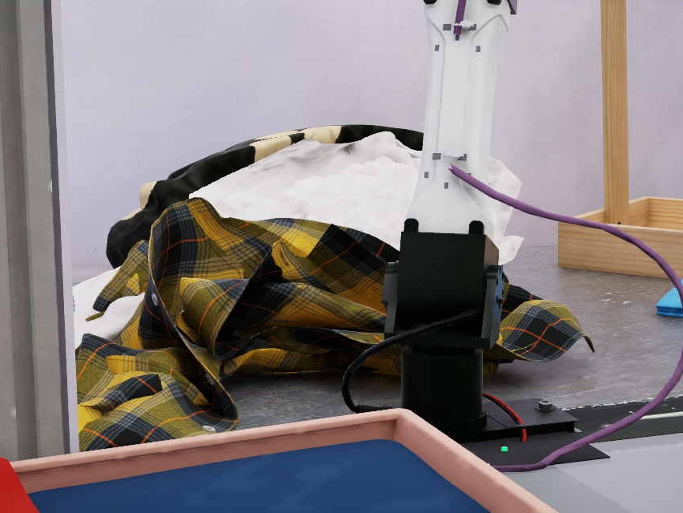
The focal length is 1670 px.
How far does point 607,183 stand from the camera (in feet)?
6.652

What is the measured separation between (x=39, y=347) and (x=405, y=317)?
1.409 feet

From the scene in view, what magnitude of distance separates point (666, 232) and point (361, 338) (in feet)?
1.980

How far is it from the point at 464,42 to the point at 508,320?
0.322 meters

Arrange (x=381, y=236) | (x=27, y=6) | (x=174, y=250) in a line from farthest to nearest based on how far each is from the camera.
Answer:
(x=381, y=236) > (x=174, y=250) > (x=27, y=6)

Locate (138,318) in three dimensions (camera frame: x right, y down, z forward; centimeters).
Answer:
(-18.0, 5.5, 147.7)

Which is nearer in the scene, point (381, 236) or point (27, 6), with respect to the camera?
point (27, 6)

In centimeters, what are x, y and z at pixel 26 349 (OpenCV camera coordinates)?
(-17.4, 5.1, 91.7)

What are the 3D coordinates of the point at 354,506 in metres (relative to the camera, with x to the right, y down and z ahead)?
(0.006, 0.120, 0.801)

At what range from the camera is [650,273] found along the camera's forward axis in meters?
1.910

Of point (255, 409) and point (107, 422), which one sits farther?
point (255, 409)

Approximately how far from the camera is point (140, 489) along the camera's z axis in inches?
32.60

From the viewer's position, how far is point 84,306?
1570 mm

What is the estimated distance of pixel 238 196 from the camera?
1719mm

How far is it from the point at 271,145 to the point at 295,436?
94.0 centimetres

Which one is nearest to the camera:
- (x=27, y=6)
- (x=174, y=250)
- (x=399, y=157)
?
(x=27, y=6)

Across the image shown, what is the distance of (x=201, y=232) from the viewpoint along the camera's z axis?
4.943 feet

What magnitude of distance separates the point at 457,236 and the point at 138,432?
28.5 cm

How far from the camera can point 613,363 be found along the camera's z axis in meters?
1.519

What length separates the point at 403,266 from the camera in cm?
126.8

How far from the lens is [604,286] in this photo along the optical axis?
6.116 feet

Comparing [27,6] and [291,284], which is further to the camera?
[291,284]

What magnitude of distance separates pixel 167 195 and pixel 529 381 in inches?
19.02
